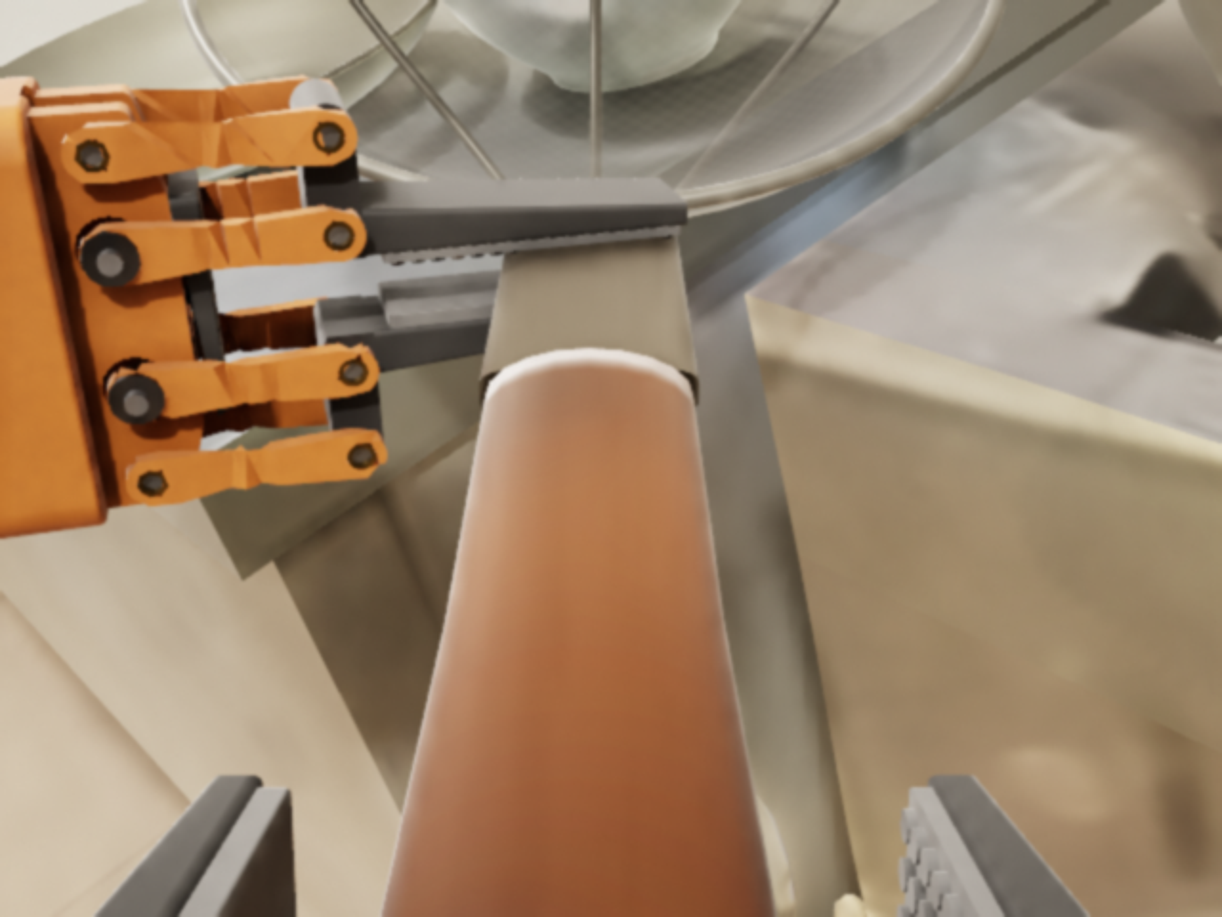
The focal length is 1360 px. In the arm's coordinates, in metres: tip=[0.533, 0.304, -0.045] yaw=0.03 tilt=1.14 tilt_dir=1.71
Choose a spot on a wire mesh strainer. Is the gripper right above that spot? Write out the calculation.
Wire mesh strainer: at (566, 598)
Going straight down, the gripper lands at: (616, 911)
Error right in the image ~ -0.002 m
Error up in the image ~ 0.033 m
Image right, in the arm's axes = (cos(yaw), sin(yaw)) = (cos(0.03), sin(0.03)) = (1.000, 0.030)
Image up, in the arm's axes = (-sin(yaw), cos(yaw)) = (-0.030, 1.000)
Move = error right * image right + error up * image up = -0.002 * (1.000, 0.030) + 0.033 * (-0.030, 1.000) = (-0.003, 0.033) m
Target = tip + move = (0.533, 0.304) + (-0.003, 0.033) = (0.530, 0.337) m
Distance to move = sqrt((-0.003)**2 + 0.033**2) = 0.033 m
Lined up (within 0.02 m)? 0.033 >= 0.02, so no
